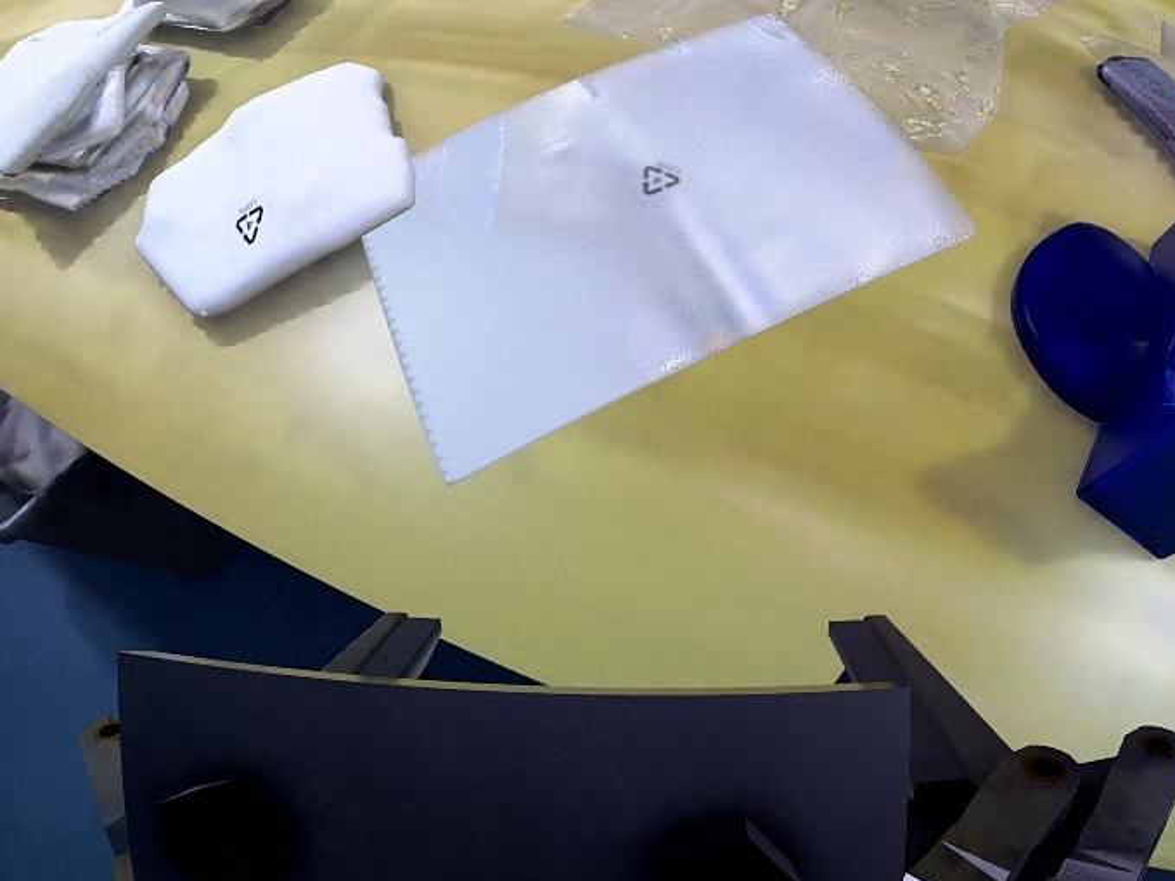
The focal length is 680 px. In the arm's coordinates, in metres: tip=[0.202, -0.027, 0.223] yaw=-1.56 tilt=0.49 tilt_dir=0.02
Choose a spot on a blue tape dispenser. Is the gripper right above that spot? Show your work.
Blue tape dispenser: pixel (1163, 395)
Going straight down, the gripper lands at: (652, 656)
Error right in the picture ≈ 0.233 m
Error up in the picture ≈ 0.101 m
Picture right, in the arm's axes = (cos(yaw), sin(yaw)) = (cos(-1.56), sin(-1.56)) = (0.011, -1.000)
Picture up, in the arm's axes = (-sin(yaw), cos(yaw)) = (1.000, 0.011)
Move = error right · picture right + error up · picture up = 0.233 · (0.011, -1.000) + 0.101 · (1.000, 0.011) = (0.104, -0.232) m
Target = tip + move = (0.202, -0.027) + (0.104, -0.232) = (0.306, -0.259) m
Length of the move = √(0.104² + (-0.232)²) = 0.254 m
Lined up (within 0.02 m)? 0.254 ≥ 0.02, so no
